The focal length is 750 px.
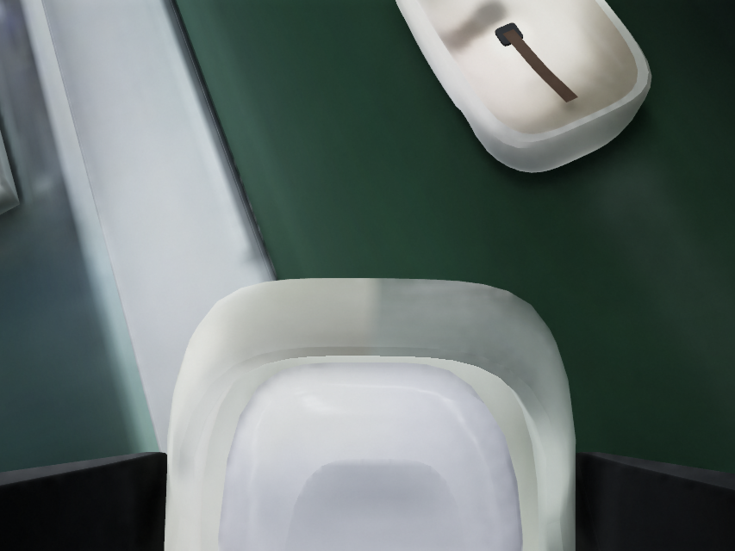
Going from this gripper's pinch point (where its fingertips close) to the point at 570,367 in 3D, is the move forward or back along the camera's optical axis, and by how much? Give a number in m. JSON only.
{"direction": "forward", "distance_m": 0.090}

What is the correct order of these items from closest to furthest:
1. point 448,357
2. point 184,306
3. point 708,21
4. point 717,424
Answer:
point 448,357 < point 717,424 < point 184,306 < point 708,21

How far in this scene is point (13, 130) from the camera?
215 mm

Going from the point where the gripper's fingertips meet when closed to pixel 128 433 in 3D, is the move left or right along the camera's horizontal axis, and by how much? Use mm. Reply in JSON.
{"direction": "left", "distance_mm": 56}

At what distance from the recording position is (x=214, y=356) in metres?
0.068

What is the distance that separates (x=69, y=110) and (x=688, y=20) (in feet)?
0.580

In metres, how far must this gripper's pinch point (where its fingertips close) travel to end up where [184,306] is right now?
0.114

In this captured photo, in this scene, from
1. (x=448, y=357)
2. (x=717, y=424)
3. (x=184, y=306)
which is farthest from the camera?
(x=184, y=306)

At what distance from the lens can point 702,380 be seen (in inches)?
6.58

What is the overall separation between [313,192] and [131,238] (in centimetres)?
4.8

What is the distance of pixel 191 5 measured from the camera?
232 mm

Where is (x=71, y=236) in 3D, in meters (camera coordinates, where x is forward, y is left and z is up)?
(0.199, 0.077, 0.010)

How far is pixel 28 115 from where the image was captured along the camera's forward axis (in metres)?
0.217

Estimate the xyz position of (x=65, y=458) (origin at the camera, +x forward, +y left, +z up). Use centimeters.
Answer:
(17.5, 7.0, -4.2)

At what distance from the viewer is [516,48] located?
0.190 metres

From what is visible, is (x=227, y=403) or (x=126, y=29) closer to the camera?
(x=227, y=403)

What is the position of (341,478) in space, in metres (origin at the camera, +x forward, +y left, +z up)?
(0.065, 0.002, -0.018)

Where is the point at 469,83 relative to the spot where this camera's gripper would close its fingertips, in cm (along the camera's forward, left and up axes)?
(9.7, -2.4, 7.2)

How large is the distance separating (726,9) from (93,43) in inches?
7.17

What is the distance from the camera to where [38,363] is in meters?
0.185

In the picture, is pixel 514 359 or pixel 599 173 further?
pixel 599 173

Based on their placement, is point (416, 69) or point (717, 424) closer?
point (717, 424)

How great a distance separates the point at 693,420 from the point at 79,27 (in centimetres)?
20.0

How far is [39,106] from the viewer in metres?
0.218

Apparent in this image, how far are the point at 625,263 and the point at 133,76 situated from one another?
14.5 cm

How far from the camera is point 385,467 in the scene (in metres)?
0.064
